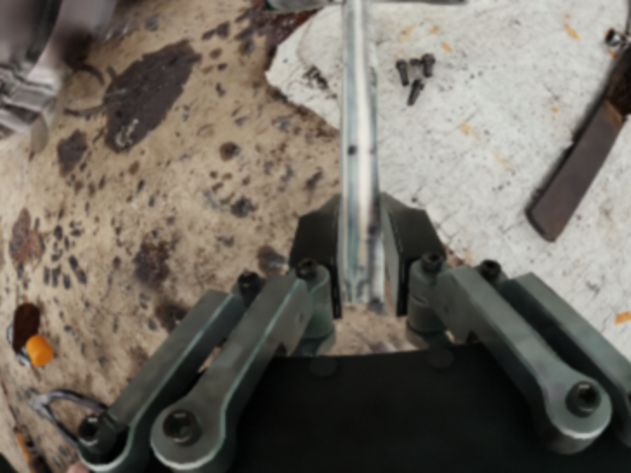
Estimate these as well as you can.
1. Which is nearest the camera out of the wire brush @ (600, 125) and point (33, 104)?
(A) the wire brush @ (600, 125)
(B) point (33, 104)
A
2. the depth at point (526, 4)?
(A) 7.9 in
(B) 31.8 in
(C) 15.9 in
A
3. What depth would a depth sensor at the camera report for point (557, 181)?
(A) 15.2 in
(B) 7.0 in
B
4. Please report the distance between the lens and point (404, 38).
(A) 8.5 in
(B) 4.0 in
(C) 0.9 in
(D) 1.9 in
A
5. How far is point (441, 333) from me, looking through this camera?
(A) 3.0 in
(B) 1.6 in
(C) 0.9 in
A
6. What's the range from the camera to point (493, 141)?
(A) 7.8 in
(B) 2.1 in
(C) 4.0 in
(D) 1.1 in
A
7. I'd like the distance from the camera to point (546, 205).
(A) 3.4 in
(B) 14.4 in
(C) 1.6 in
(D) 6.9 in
D
